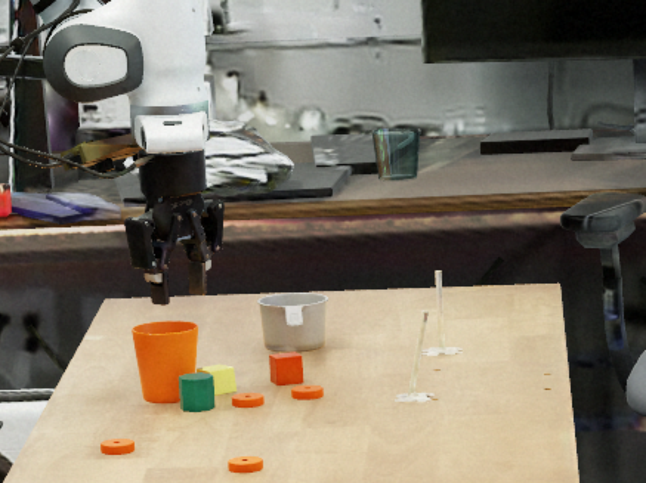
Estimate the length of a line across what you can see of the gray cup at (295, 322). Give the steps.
True size ~ 7.9 cm
Endpoints: (261, 322), (326, 322)
Size in pixels = 326 - 261 = 65 px
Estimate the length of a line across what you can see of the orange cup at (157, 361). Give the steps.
True size ~ 6.7 cm
Endpoints: (137, 361), (196, 361)
Size in pixels = 196 - 137 = 59 px
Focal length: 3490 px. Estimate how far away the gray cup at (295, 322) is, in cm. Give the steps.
Distance = focal length * true size / size in pixels = 3490 * 7.9 / 65 = 424.2 cm
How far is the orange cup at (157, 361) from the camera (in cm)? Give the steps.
Distance = focal length * true size / size in pixels = 3490 * 6.7 / 59 = 396.3 cm
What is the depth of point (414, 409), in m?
3.896
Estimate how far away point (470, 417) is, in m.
3.845
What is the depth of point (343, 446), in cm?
373.7
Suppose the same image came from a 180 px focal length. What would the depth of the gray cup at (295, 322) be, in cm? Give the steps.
Distance = focal length * true size / size in pixels = 180 * 7.9 / 65 = 21.9 cm
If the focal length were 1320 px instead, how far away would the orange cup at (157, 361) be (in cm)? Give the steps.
Distance = focal length * true size / size in pixels = 1320 * 6.7 / 59 = 149.9 cm
